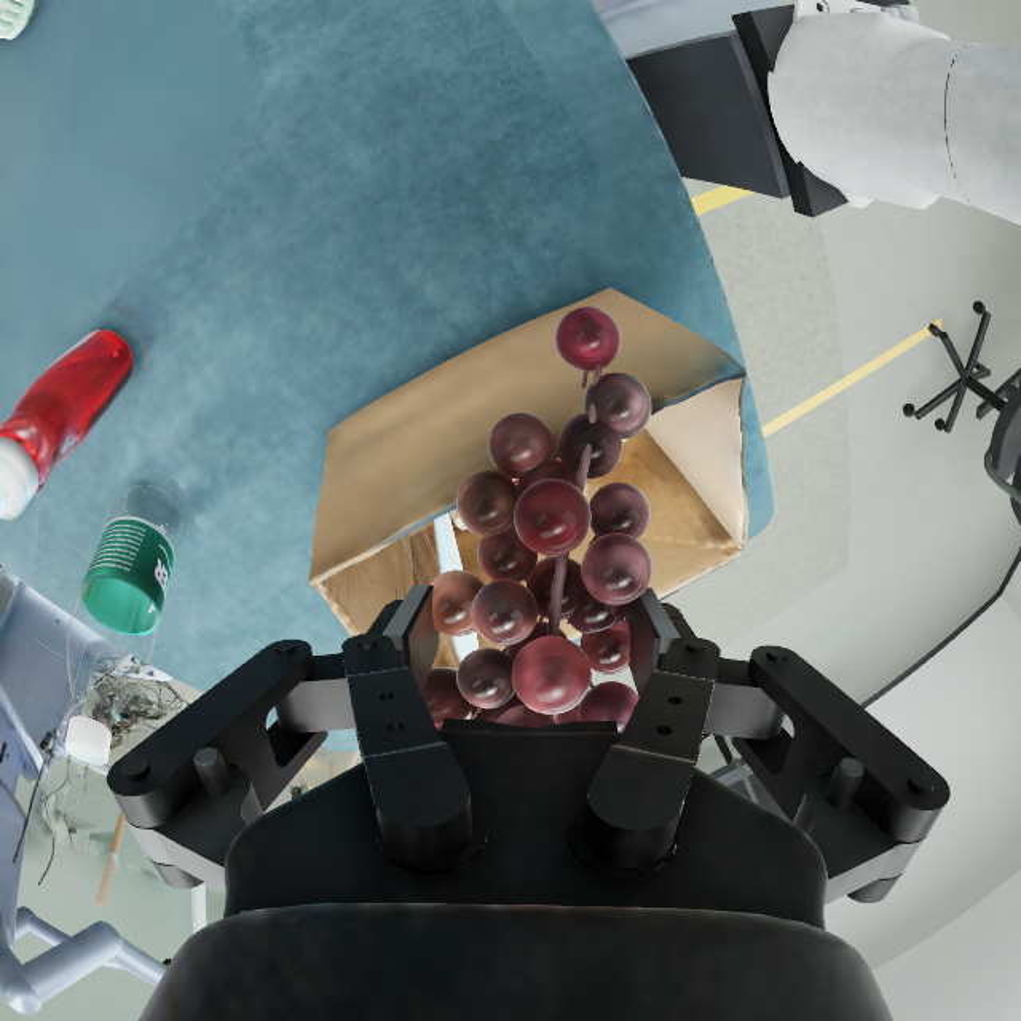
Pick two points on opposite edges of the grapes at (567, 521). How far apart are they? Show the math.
Actual span ≈ 5.4 cm
Opposite edges: (457, 513), (647, 527)
Span in pixels = √((647 - 457)² + (527 - 513)²) = 191 px
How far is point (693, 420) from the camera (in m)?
0.299
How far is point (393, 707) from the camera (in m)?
0.077
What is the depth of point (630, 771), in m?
0.058
